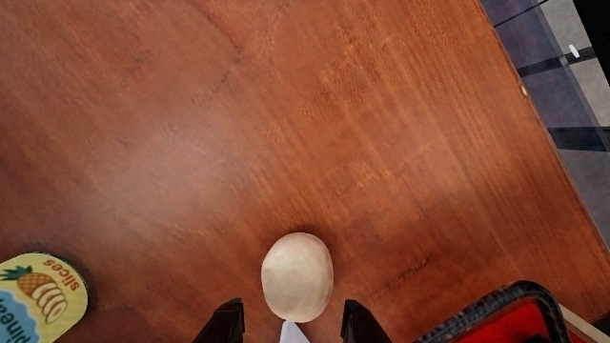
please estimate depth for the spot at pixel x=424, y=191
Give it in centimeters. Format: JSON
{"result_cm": 14.6}
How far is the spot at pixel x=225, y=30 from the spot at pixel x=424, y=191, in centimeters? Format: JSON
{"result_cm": 16.2}
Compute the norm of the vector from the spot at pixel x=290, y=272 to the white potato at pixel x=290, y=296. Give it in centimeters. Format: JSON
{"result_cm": 1.3}
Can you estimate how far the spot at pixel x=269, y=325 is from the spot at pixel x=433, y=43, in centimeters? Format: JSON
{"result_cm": 22.2}
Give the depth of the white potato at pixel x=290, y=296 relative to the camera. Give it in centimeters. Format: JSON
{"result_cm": 12.2}
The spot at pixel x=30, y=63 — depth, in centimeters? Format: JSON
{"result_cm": 13.5}
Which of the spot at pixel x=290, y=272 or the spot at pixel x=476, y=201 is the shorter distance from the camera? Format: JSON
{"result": "spot at pixel x=290, y=272"}
